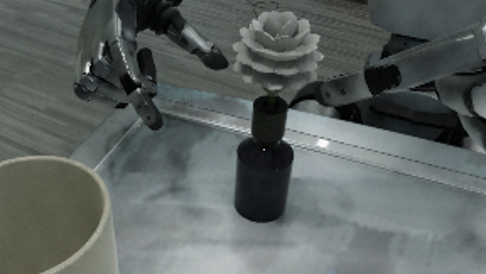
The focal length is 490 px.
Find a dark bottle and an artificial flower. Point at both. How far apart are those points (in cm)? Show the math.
Dark bottle: pixel (257, 203), depth ≈ 36.4 cm
Artificial flower: pixel (291, 56), depth ≈ 28.3 cm
Offset in the image plane ≈ 9.5 cm
Depth offset = 36.4 − 28.3 = 8.1 cm
Straight-line distance = √(offset in the image plane² + depth offset²) = √(9.5² + 8.1²) = 12.5 cm
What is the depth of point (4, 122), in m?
1.87
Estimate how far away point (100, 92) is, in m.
0.36
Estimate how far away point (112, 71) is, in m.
0.34
